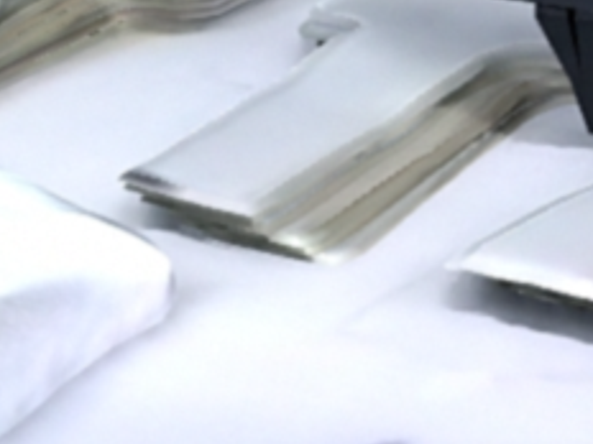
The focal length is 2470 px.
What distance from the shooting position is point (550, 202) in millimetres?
1160

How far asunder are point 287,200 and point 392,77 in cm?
15.8

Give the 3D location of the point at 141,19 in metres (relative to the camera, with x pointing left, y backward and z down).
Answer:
(0.094, -1.511, -0.123)

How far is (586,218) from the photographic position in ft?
3.695

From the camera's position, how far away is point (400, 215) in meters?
1.207

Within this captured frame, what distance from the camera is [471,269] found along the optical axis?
109.4 centimetres

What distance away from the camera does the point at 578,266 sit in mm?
1076

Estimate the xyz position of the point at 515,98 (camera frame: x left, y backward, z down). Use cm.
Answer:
(-11.7, -132.7, -6.7)

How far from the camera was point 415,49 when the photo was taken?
53.65 inches

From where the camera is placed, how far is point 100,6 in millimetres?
1503

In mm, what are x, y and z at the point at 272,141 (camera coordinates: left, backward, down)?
(12, -1252, -41)

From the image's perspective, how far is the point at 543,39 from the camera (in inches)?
53.73

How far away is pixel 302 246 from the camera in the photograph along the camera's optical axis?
3.824 feet
